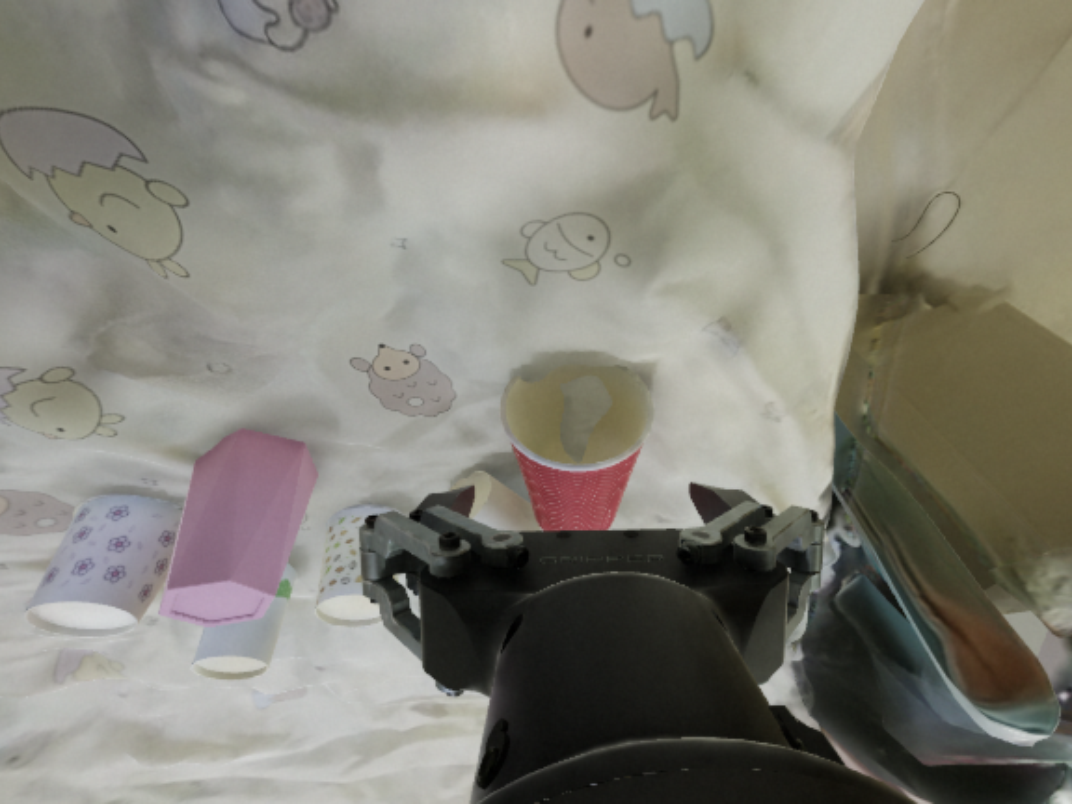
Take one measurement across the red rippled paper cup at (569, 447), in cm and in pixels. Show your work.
Physical size ≈ 7.0 cm
Endpoints: (512, 447), (642, 447)
Size in the image = 642 − 512 = 130 px
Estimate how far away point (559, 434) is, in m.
0.34
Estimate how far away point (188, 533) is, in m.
0.24
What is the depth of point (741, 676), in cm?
6.7
